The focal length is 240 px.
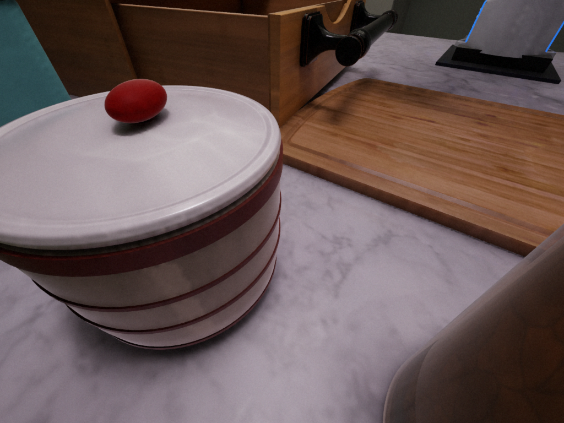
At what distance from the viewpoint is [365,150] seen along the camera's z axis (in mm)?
245

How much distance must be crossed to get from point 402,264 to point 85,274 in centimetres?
16.7

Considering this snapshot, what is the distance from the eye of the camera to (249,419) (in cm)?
10.4

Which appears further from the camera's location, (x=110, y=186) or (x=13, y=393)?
(x=13, y=393)

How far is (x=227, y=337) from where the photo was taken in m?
0.13

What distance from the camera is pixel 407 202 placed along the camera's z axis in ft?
0.63

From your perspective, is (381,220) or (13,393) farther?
(381,220)

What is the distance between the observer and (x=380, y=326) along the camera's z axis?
0.437 feet

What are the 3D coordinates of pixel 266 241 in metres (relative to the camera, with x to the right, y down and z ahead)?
(-0.007, 0.012, 0.101)

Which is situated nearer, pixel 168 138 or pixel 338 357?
pixel 168 138

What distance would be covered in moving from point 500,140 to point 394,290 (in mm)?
244

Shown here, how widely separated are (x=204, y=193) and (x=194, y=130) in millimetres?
32

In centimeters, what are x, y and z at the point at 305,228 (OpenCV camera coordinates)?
(1.8, 1.3, 18.4)

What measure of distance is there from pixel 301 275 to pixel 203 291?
0.08 m

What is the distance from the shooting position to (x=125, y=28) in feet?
0.91

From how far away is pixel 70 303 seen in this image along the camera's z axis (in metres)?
0.08

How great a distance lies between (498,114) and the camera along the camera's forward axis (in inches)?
12.60
